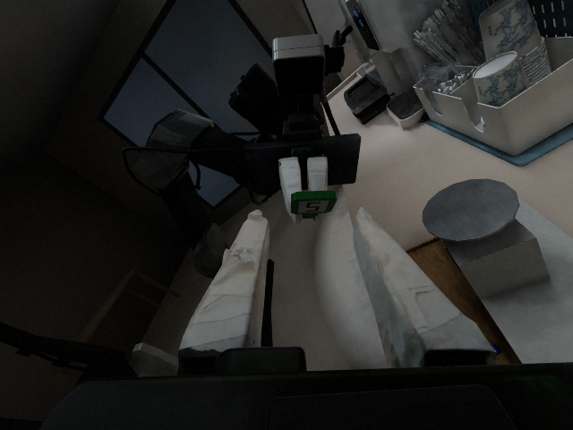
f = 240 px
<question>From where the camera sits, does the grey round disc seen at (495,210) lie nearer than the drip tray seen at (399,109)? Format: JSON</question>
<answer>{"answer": true}</answer>
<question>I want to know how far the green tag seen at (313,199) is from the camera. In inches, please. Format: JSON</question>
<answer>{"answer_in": 5.2}</answer>
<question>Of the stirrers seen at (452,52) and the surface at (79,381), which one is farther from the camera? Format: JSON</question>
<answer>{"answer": "stirrers seen at (452,52)"}</answer>
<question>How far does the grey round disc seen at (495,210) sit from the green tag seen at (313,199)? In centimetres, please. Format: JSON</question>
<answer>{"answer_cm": 18.7}</answer>
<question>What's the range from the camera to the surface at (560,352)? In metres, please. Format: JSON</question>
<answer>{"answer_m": 0.206}</answer>
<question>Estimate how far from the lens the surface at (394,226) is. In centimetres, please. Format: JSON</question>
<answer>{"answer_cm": 48.0}</answer>
